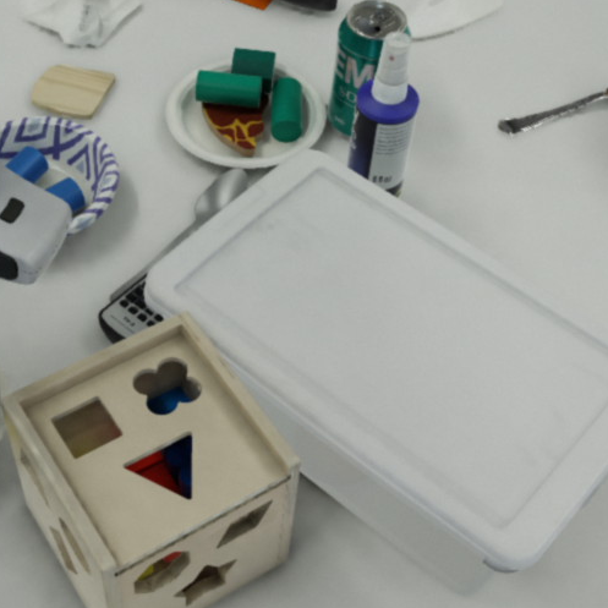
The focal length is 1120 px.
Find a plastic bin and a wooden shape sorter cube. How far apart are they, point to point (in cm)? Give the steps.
Plastic bin: at (385, 504), depth ≈ 76.8 cm
Wooden shape sorter cube: at (75, 467), depth ≈ 70.1 cm
Gap in the image plane ≈ 20.5 cm
Depth gap = 76.8 - 70.1 = 6.7 cm
Total distance = √(gap in the image plane² + depth gap²) = √(20.5² + 6.7²) = 21.6 cm
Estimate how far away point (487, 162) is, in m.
1.061
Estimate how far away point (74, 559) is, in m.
0.732
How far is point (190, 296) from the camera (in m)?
0.802
